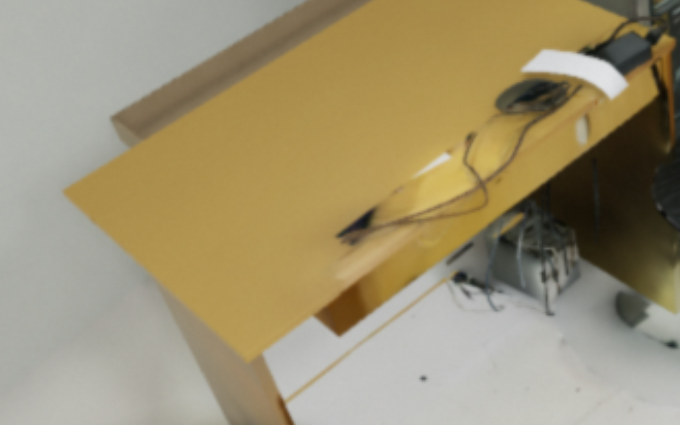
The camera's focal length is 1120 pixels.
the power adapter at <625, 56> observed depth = 1.98 m.
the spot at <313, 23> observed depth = 2.55 m.
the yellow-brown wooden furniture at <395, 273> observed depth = 1.85 m.
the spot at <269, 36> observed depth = 2.49 m.
